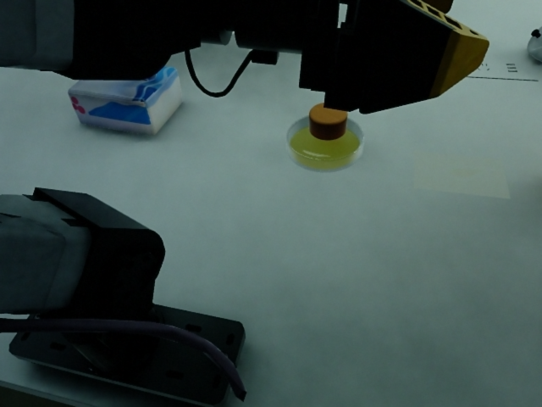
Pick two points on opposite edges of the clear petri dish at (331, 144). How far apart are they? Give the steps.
Real span: about 9.8 cm
Opposite edges: (286, 142), (363, 146)
Span in the image = sqrt((363 - 286)^2 + (146 - 142)^2) = 77 px
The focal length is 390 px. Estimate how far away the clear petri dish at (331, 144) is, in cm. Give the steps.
Depth = focal length * real span / span in the image = 390 * 9.8 / 77 = 49.6 cm
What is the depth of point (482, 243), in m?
0.408
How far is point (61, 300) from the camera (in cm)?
22.3
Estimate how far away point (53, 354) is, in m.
0.332
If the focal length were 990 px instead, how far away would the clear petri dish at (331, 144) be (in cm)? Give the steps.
Depth = focal length * real span / span in the image = 990 * 9.8 / 77 = 126.0 cm
